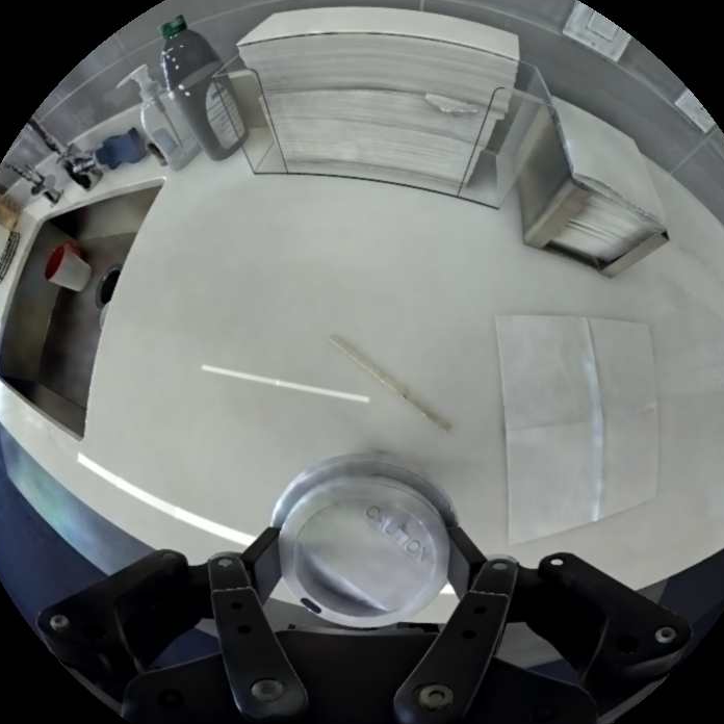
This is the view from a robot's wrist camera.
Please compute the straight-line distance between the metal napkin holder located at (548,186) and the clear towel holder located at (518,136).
It comes to 0.063 m.

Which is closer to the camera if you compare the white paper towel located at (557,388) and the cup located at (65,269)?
The white paper towel is the nearer one.

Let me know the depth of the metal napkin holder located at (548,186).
I'd estimate 0.214 m.

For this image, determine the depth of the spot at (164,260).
0.292 m or so.

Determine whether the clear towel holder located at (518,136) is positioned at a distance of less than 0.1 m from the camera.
Nope.

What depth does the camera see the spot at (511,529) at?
About 0.226 m from the camera.

